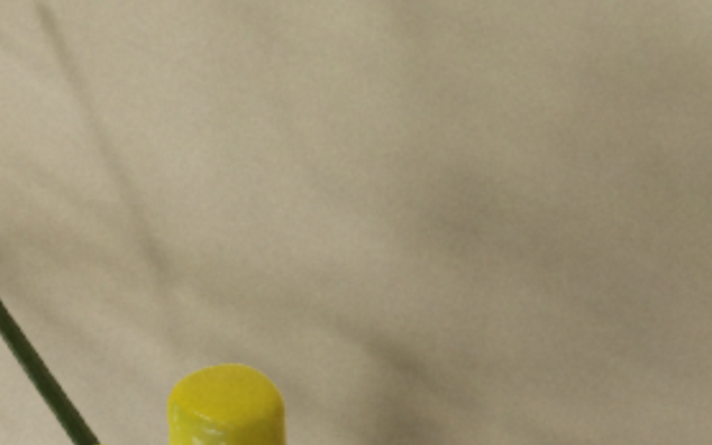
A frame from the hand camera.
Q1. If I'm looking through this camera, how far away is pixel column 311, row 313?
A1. Approximately 18.0 centimetres.

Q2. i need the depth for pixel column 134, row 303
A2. Maybe 20.9 centimetres.

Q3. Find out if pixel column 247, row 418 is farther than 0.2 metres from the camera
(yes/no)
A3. No

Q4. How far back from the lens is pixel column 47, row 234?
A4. 22.1 centimetres, roughly.

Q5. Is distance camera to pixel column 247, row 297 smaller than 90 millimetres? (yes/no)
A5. No

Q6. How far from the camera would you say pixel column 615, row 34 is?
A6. I'd estimate 13.2 centimetres.

